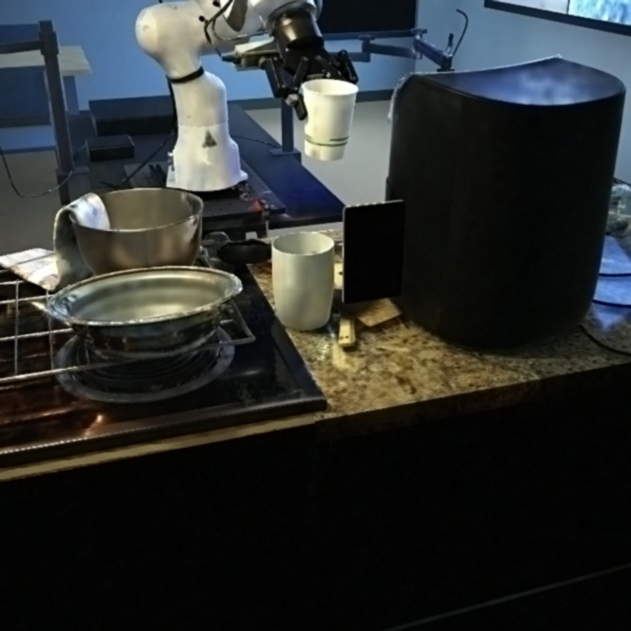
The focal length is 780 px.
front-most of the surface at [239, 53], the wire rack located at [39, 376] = wire rack located at [39, 376]
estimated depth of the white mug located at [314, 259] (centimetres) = 108.4
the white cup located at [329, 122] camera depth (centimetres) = 120.1
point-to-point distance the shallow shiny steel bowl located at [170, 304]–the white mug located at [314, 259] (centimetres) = 21.0
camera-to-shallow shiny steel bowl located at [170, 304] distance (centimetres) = 108.8
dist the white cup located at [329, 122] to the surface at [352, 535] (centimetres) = 61.2
